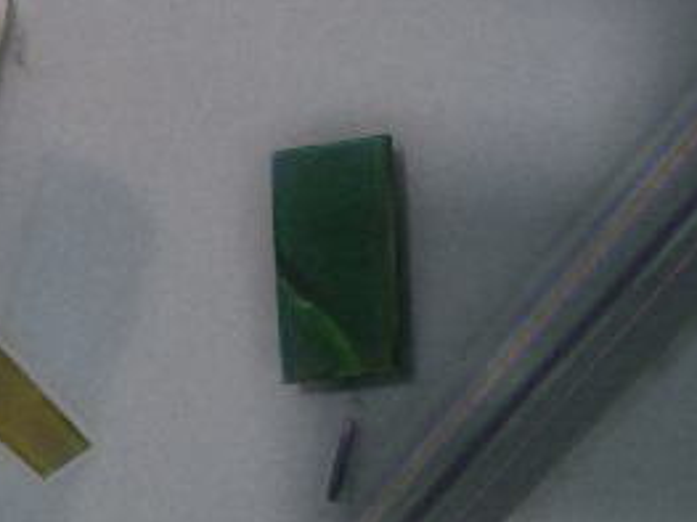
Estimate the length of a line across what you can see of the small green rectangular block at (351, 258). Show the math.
Actual size ≈ 2.1 cm
Endpoints: (275, 262), (394, 256)
Apparent size = √((394 - 275)² + (262 - 256)²) = 119 px
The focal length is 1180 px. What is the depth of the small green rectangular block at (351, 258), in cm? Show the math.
Depth = focal length × actual size / apparent size = 1180 × 2.1 / 119 = 20.8 cm
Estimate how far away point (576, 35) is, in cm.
19.4
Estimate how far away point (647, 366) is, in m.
0.22
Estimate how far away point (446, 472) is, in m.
0.23
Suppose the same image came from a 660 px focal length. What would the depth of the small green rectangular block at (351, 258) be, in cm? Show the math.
Depth = focal length × actual size / apparent size = 660 × 2.1 / 119 = 11.6 cm
